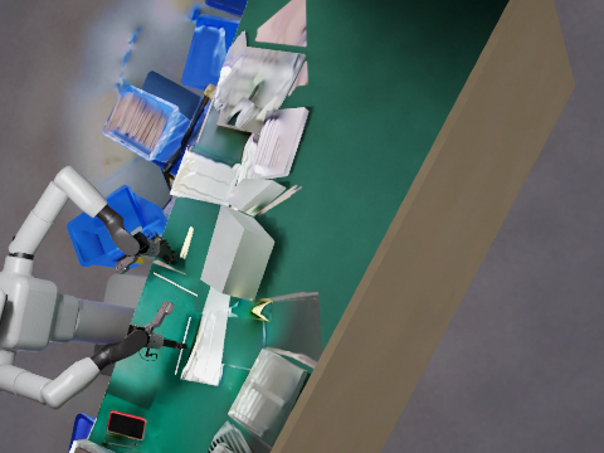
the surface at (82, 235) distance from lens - 4.1m
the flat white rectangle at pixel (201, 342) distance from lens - 3.2m
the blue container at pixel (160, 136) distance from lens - 3.8m
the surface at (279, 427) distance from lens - 3.0m
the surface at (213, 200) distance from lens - 3.3m
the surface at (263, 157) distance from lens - 3.2m
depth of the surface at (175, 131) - 3.9m
